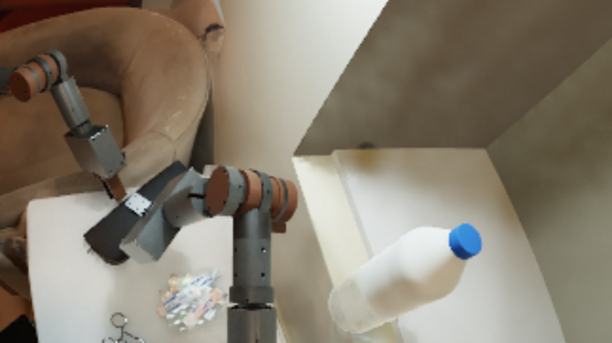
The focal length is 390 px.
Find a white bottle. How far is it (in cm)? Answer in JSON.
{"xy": [402, 268], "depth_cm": 36.8}
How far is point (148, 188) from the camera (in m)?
0.75
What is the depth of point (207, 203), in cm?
43.5
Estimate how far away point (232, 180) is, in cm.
40.4
